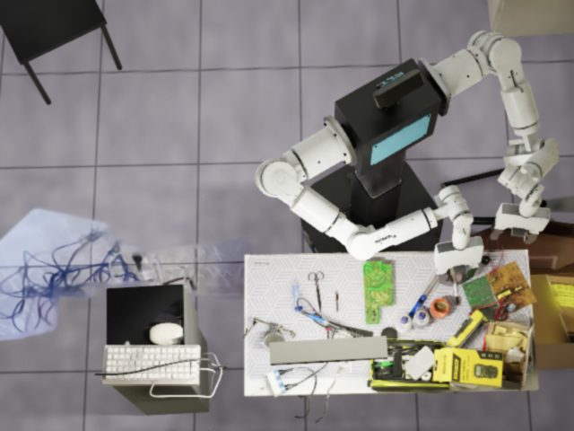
### I'm wondering how far the green circuit board near (x=375, y=276) is from the white keyboard near (x=142, y=359).
0.85 m

### Along the viewing direction, how far away is point (x=352, y=241)?
3.41 m

### Estimate, in the real 3D scene, the distance from the yellow multimeter carton near (x=476, y=368) to the brown circuit board near (x=511, y=276).
0.43 m

### At what distance from the camera does the brown circuit board near (x=511, y=276) appear?
3.79 m

### i need the depth for the yellow multimeter carton near (x=476, y=368)
3.51 m

### Which is further into the scene, point (x=76, y=19) or the white keyboard near (x=142, y=359)?
point (x=76, y=19)

### For the log: distance between point (x=352, y=241) and point (x=325, y=294)?
0.44 m

### How far off is the green circuit board near (x=375, y=276) from whoever took this picture?
3.76 m

